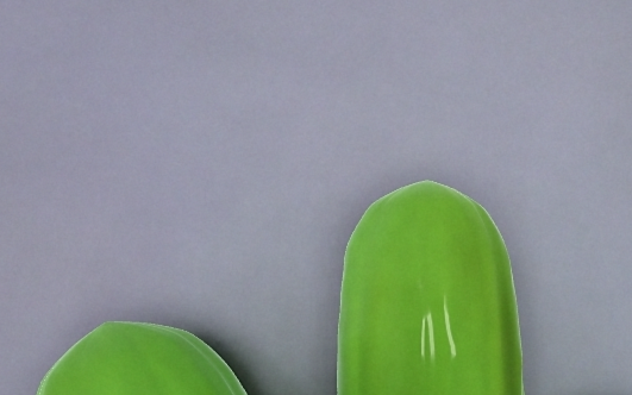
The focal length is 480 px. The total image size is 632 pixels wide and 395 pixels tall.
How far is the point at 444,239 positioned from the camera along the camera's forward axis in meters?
0.107

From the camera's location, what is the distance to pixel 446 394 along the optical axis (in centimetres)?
9.5

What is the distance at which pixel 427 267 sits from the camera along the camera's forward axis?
0.105 metres

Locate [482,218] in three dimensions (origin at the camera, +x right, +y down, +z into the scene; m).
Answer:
(0.043, 0.005, 0.115)

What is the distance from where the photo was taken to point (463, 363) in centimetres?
9.6

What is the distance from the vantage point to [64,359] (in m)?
0.119

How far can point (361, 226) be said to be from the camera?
124mm

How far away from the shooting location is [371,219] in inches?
4.79

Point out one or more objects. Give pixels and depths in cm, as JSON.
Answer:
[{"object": "green elongated vegetable", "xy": [446, 265], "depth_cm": 10.4}]

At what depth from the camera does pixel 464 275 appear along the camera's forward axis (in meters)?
0.103

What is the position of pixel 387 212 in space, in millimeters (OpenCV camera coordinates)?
(19, 4, 118)
